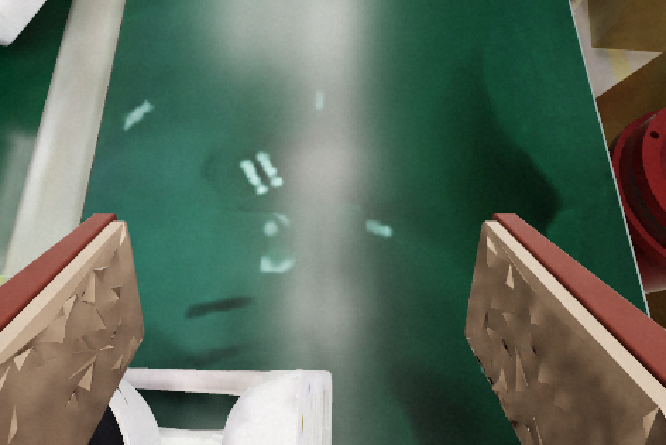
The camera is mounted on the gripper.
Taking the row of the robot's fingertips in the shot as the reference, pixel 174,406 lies below it.
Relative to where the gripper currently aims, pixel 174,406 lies 7 cm left and 16 cm down.
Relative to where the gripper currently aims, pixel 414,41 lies 9 cm right and 3 cm up.
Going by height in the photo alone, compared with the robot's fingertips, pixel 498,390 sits lower.
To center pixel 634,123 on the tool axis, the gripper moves 27 cm right and 3 cm down.
